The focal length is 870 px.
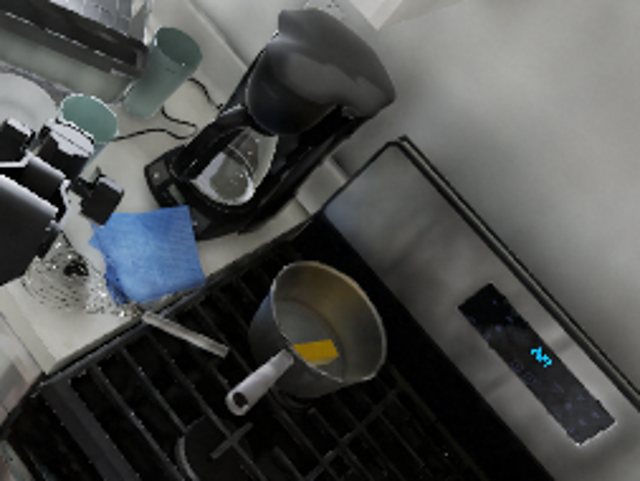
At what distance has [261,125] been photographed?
49.82 inches

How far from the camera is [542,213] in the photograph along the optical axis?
1382 mm

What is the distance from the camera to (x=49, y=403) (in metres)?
1.007

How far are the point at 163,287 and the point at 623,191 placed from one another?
0.670 meters

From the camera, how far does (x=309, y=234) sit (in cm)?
144.5

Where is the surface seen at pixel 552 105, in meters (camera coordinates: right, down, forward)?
(0.332, -0.196, 1.317)

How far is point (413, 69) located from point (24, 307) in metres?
0.713

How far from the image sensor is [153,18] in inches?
63.59

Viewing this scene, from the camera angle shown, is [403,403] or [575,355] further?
[403,403]

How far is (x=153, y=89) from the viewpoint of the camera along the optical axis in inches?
54.46

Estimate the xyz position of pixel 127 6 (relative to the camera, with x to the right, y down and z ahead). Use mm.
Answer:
(-349, -427, 1545)

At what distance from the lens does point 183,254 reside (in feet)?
4.301

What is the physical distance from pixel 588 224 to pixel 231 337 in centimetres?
55.3

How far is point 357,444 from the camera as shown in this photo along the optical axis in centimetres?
135.0

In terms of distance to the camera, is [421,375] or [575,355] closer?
[575,355]

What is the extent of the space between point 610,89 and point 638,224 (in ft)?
0.645

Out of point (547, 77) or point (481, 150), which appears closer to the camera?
point (547, 77)
